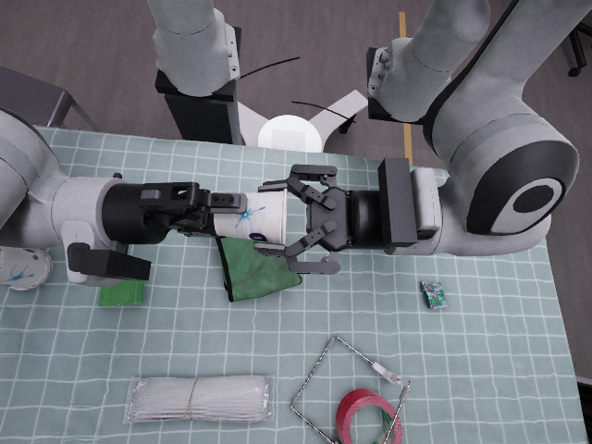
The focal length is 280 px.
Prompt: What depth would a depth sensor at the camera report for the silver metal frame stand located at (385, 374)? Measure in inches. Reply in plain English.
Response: The estimated depth of the silver metal frame stand located at (385, 374) from the camera is 19.9 in.

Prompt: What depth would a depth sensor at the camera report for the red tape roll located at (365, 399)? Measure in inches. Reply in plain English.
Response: The estimated depth of the red tape roll located at (365, 399) from the camera is 18.8 in.

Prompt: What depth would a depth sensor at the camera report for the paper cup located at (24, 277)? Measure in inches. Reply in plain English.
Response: The estimated depth of the paper cup located at (24, 277) from the camera is 18.2 in.

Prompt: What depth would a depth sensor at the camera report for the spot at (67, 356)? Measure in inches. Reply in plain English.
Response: The estimated depth of the spot at (67, 356) from the camera is 18.6 in.

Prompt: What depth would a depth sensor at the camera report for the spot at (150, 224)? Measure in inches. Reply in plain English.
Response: The estimated depth of the spot at (150, 224) from the camera is 12.7 in.

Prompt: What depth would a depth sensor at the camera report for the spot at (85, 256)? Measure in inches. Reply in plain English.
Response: The estimated depth of the spot at (85, 256) from the camera is 11.2 in.

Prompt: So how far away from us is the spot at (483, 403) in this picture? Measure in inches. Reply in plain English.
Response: The spot at (483, 403) is at a depth of 21.3 in.

